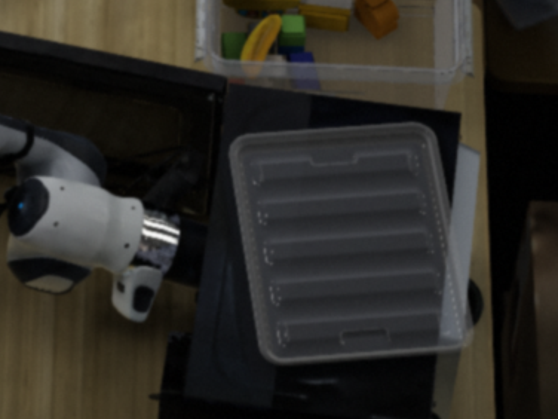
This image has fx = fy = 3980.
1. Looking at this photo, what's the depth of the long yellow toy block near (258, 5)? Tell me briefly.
The long yellow toy block near (258, 5) appears at a camera distance of 16.0 feet.
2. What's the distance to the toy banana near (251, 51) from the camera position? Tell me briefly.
In camera coordinates, the toy banana near (251, 51) has a depth of 15.7 feet.
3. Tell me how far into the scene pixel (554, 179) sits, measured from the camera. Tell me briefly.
The distance between the lens and pixel (554, 179) is 19.4 feet.
